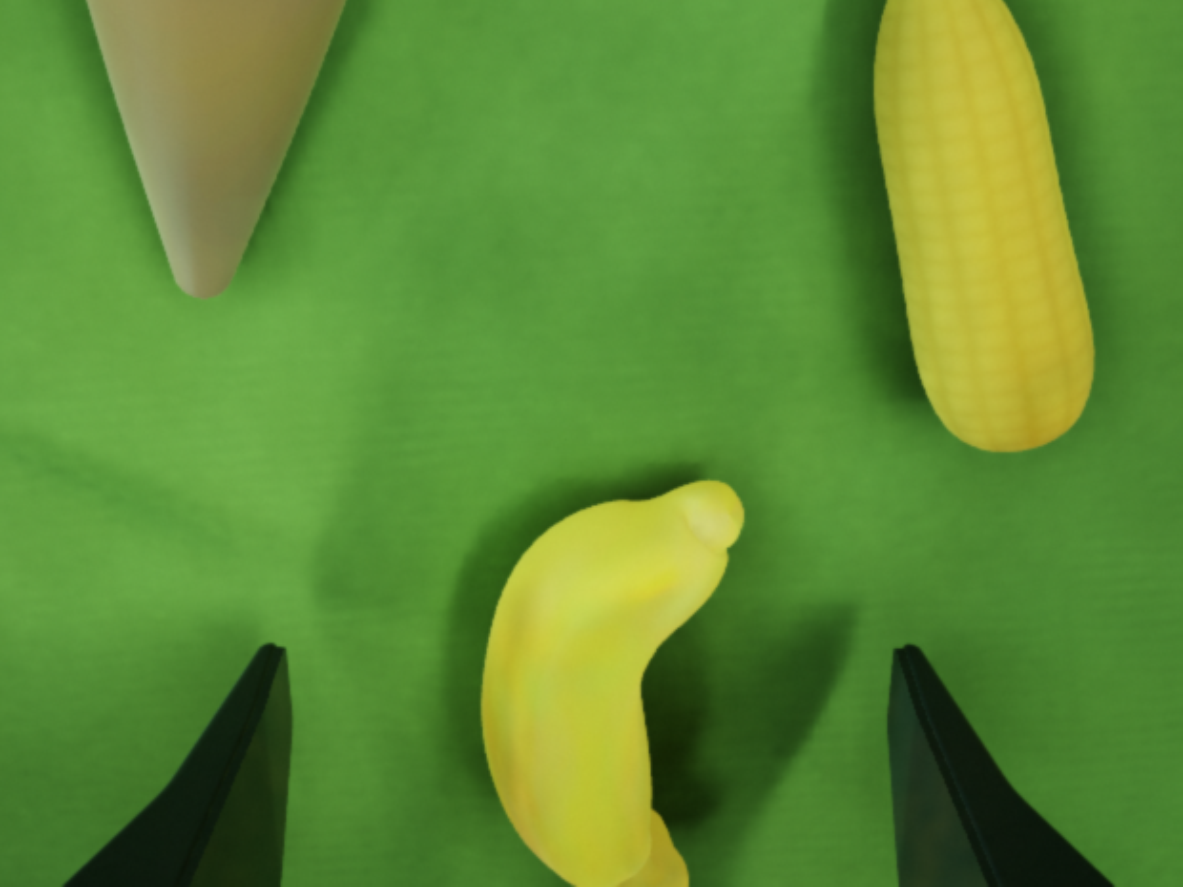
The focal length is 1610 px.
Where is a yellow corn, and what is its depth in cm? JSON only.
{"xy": [975, 220], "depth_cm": 15.3}
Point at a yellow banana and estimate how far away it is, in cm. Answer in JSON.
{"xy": [569, 634], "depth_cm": 17.7}
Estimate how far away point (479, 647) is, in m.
0.203
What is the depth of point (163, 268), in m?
0.174
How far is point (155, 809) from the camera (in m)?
0.161
